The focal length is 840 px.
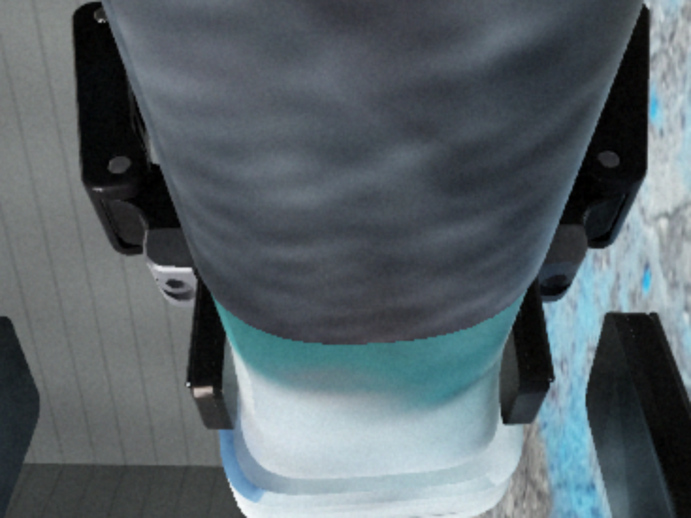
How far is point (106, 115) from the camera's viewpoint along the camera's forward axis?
0.18 metres

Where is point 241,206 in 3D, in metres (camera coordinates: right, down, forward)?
(-0.010, -0.005, 0.084)

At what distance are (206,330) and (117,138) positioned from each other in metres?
0.05

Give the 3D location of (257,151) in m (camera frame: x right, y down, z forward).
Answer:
(-0.008, -0.010, 0.075)

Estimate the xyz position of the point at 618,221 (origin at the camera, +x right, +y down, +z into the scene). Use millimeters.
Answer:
(61, -8, 186)

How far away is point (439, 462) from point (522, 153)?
0.10 meters

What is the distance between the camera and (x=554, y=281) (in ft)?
0.59

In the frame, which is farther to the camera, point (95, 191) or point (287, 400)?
point (95, 191)

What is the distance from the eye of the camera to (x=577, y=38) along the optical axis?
6.6 cm

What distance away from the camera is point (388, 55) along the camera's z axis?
0.06 metres

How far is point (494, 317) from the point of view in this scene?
11.5 cm

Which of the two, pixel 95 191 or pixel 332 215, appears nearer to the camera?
pixel 332 215

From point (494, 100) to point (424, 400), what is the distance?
75 millimetres

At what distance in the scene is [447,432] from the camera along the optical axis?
0.506 feet

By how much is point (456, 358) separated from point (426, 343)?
10 millimetres

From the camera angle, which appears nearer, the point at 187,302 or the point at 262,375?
the point at 262,375

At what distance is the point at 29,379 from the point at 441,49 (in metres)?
0.09

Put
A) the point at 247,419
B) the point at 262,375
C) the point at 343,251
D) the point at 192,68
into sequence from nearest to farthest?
1. the point at 192,68
2. the point at 343,251
3. the point at 262,375
4. the point at 247,419

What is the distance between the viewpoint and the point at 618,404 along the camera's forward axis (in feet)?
0.37

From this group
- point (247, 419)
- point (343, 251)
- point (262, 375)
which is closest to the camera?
point (343, 251)

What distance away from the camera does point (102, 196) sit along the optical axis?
0.18m

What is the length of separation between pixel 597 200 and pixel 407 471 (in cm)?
7.0

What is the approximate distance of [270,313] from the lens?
10.5cm
